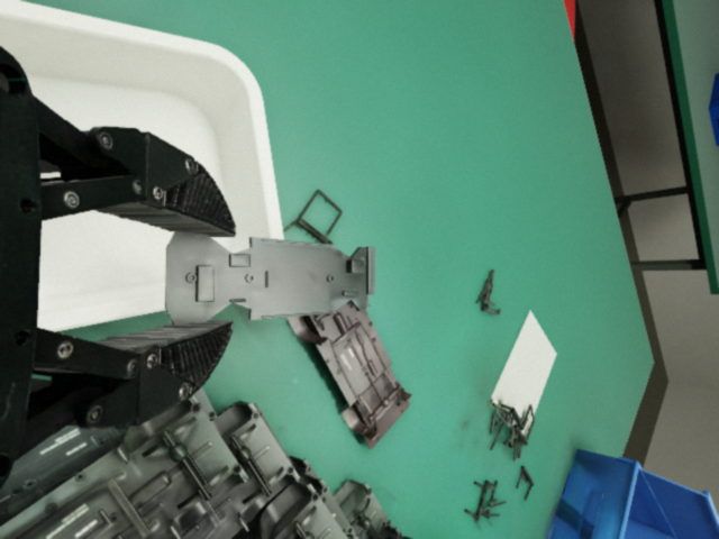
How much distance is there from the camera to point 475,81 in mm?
538

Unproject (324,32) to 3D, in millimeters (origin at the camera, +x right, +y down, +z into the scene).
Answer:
(-38, -257, 376)

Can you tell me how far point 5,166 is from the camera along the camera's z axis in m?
0.061

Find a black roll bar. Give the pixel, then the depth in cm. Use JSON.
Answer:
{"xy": [305, 226], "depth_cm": 35.0}

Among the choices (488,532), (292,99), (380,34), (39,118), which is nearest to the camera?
(39,118)

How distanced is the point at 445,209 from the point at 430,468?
1.155ft

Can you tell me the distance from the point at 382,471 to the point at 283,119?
40.8 cm

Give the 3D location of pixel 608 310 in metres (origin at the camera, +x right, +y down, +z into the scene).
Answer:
(0.603, 0.099, 0.840)

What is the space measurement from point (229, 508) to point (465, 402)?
1.176ft

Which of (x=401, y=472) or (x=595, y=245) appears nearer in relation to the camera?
(x=401, y=472)

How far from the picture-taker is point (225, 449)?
0.238 m

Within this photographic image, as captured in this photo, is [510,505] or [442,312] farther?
[510,505]

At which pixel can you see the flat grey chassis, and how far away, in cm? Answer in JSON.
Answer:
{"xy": [196, 293], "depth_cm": 17.4}

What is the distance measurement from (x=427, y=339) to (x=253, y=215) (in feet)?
0.941

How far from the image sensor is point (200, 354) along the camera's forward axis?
0.151 m

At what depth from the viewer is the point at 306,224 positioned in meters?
0.350

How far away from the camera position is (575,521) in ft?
2.071

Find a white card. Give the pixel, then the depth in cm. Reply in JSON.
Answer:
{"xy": [520, 389], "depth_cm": 59.3}

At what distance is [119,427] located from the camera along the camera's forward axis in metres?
0.106

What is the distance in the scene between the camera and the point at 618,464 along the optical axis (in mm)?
648
